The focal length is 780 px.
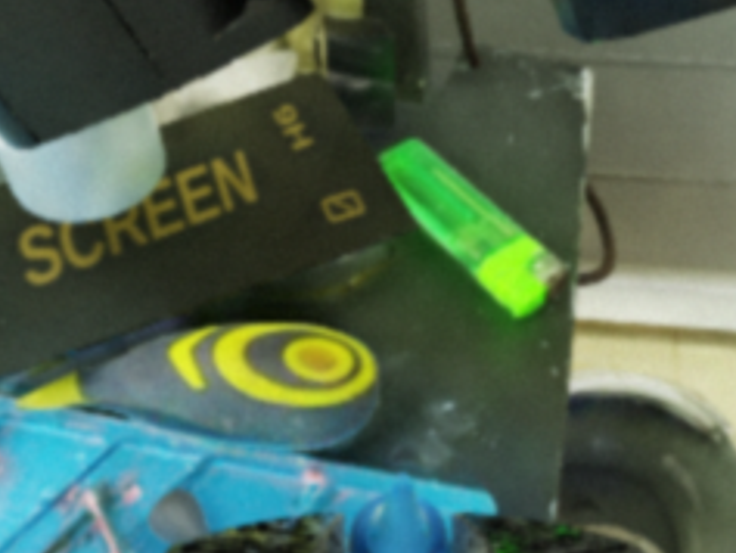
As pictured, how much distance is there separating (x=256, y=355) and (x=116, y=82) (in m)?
0.104

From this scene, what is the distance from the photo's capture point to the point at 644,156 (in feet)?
3.164

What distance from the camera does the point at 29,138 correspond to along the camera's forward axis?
12.3 cm

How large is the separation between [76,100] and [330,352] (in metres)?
0.104

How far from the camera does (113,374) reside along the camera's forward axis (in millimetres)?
211

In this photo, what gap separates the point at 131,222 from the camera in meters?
0.237

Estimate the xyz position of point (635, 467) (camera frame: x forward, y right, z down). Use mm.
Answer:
(1044, 363, 263)

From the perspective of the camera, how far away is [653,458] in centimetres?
101.1

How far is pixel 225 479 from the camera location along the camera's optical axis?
8.28 inches

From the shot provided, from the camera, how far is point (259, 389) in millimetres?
197

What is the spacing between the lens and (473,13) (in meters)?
0.852

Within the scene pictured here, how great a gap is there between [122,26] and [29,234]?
0.148 meters

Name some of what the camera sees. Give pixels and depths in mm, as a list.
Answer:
- black screen protector packet (194, 237): 235 mm
- green lighter (510, 253): 255 mm

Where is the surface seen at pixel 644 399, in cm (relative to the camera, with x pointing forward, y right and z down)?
(95.0, 34.0, 15.4)
